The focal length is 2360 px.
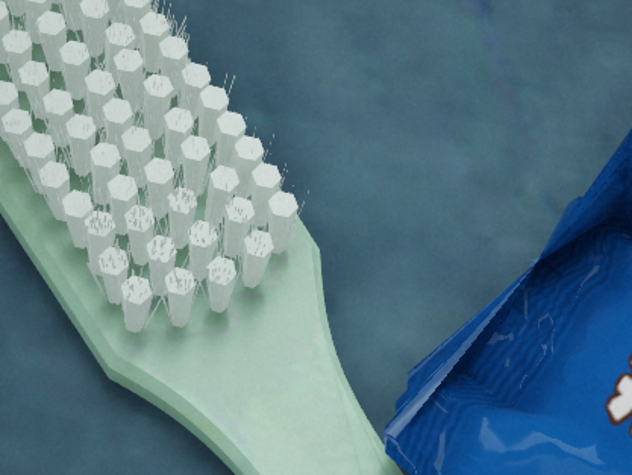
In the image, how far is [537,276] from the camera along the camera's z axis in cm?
30.8

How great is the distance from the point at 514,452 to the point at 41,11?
0.09 metres

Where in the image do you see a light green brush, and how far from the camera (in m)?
(50, 103), 0.308 m

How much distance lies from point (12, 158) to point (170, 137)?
2.2cm

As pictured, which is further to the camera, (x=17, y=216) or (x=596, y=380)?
(x=17, y=216)

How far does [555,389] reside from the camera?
292 mm

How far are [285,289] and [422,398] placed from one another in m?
0.03

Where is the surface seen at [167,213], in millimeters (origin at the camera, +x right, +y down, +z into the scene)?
(-20, -3, 313)

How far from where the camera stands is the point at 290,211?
30.2 centimetres

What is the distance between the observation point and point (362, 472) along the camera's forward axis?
0.29m

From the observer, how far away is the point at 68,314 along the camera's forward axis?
30.8cm

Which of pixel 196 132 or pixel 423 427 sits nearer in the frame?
pixel 423 427

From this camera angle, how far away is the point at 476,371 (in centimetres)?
29.8

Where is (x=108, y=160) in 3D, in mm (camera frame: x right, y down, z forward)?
(-27, -10, 305)

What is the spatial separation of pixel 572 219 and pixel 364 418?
0.04 meters

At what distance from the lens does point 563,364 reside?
294 mm

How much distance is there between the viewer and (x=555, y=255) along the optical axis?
31.0cm
